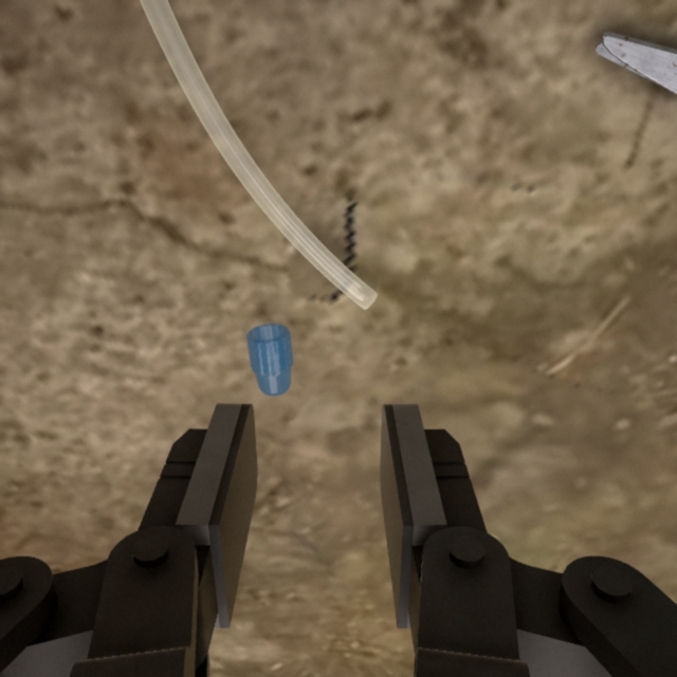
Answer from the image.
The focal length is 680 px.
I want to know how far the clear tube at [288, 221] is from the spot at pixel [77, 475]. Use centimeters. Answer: 10.4
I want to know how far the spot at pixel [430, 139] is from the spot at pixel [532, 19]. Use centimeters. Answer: 3.3
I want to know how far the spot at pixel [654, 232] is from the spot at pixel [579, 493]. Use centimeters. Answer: 8.3
